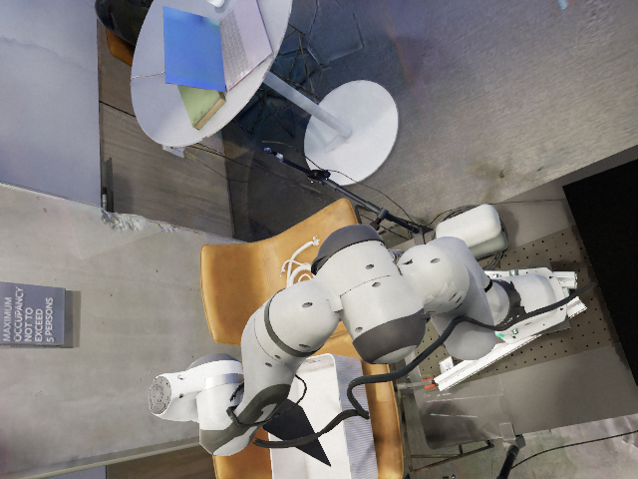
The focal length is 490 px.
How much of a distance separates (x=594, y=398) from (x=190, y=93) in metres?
1.554

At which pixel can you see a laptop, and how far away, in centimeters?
(210,53), 169.1 centimeters

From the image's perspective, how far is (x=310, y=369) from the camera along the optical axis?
1.674 meters

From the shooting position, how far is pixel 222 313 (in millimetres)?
1646

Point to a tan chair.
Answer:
(385,429)

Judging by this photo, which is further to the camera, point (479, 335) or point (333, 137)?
point (333, 137)

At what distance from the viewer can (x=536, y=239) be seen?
4.313ft

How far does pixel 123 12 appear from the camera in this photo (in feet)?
7.139

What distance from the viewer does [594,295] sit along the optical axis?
1.204 metres

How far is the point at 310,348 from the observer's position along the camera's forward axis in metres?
0.720

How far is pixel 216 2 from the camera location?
5.821 ft

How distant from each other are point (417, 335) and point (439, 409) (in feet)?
2.627

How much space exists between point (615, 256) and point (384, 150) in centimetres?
151.4

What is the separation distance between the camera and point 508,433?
4.133 ft

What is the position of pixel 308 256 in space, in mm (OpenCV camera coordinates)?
(-38, 63, 1775)

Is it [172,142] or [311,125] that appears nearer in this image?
[172,142]

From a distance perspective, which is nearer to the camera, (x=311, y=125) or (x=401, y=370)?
(x=401, y=370)

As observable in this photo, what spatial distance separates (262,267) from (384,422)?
706mm

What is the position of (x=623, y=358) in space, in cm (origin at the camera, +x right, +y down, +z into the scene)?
(71.9, 28.1, 115.5)
